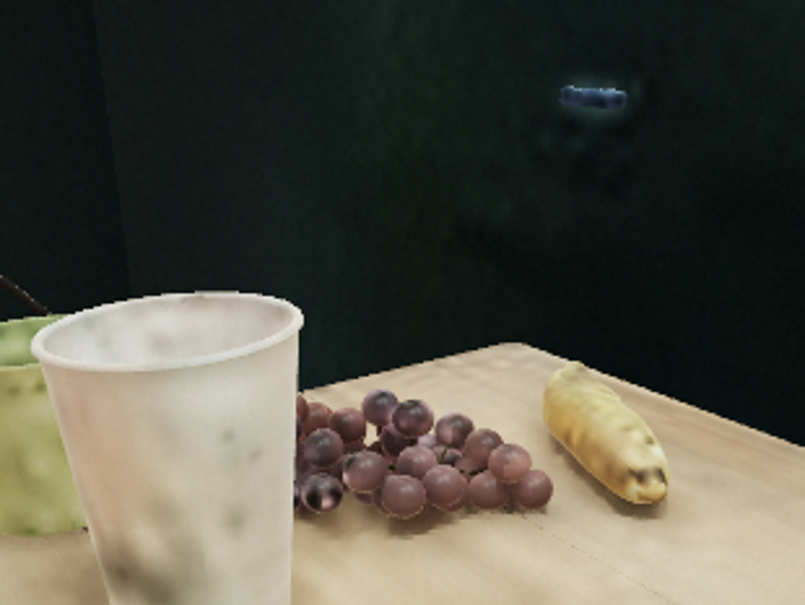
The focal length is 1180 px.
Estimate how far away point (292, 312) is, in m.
0.402
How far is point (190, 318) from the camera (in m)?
0.431
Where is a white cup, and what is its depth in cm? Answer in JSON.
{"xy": [180, 515], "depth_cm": 37.2}
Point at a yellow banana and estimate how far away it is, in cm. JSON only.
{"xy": [575, 416], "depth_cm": 53.1}
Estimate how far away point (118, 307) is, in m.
0.420
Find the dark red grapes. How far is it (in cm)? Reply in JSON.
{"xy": [323, 447], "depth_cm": 50.1}
